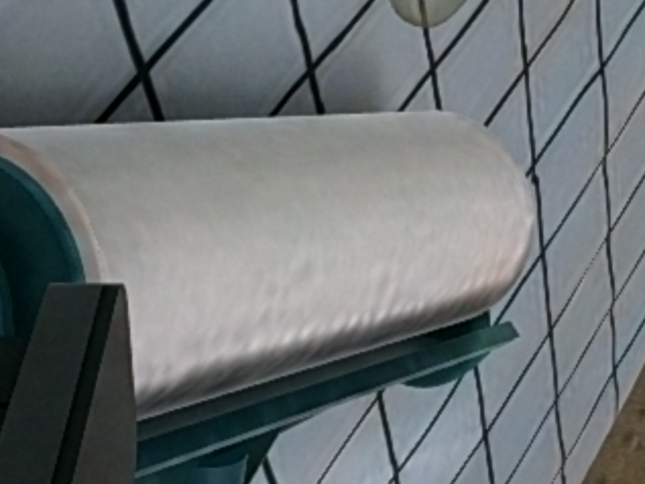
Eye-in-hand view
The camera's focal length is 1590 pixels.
Input: What distance separates the spot at [599, 383] from the camera? I need it in inches. Leave out the unit.
Output: 23.5
Input: how far is the spot at [587, 464] from the spot at [560, 204] in real life
I need it in inches. Leave out the unit.
Output: 5.8
Input: Am I right that the spot at [157, 169] is closer to the camera than the spot at [560, 204], or not?
Output: yes
Input: For the log: distance between the spot at [245, 281] and the spot at [1, 15]? I need it in inches. Leave out the unit.
Output: 2.3
Input: What distance is the spot at [587, 464] from the camera at? I need it in inches. Leave out the unit.
Output: 24.1
Input: Please tell me the depth of the spot at [1, 15] as seen from the camera. I need it in inches. Leave out the unit.
Output: 10.1
Input: dist the spot at [222, 273] to the spot at [157, 169]? I need it in inches. Leave out the unit.
Output: 0.7
Input: The spot at [222, 273] is how far from the camera? I need it in inches. Leave out the unit.
Output: 9.7
